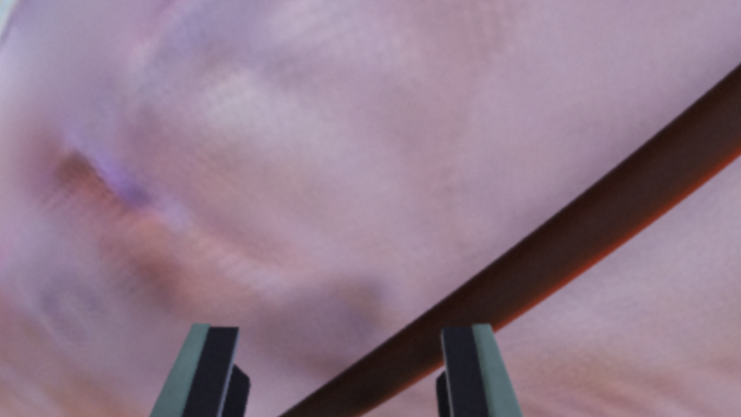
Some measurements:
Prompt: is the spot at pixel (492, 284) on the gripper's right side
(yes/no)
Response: yes

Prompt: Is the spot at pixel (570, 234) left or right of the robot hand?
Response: right

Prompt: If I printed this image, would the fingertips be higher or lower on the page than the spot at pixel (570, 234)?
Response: lower

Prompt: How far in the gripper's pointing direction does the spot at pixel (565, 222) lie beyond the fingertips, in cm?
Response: 1.2 cm

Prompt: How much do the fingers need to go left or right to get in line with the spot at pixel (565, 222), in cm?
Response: right by 5.6 cm

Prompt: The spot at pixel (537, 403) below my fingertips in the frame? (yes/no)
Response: yes

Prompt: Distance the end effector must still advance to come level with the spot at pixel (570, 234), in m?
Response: 0.009 m

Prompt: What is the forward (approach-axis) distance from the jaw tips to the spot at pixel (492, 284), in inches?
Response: 0.5 in

